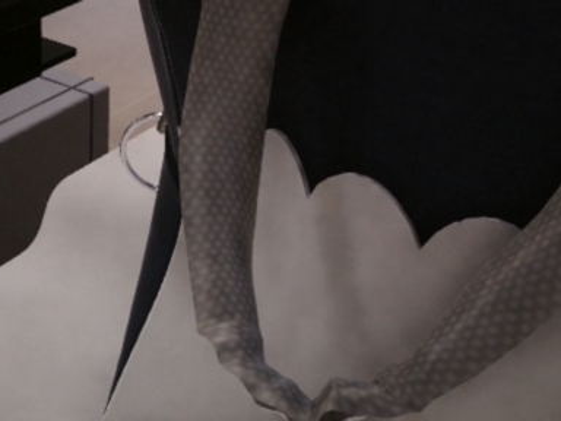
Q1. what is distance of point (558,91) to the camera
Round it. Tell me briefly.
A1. The camera sees point (558,91) at a depth of 25 cm.

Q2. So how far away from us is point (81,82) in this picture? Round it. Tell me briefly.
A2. The distance between the lens and point (81,82) is 181 cm.

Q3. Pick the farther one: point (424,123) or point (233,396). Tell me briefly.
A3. For point (424,123) versus point (233,396), the deeper object is point (233,396).

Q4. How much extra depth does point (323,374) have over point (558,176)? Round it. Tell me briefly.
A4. From the viewpoint, point (323,374) is farther than point (558,176) by approximately 4 cm.

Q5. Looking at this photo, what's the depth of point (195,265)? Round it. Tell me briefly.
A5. The camera sees point (195,265) at a depth of 26 cm.

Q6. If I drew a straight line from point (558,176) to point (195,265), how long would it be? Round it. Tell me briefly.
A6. The vector from point (558,176) to point (195,265) has a length of 7 cm.

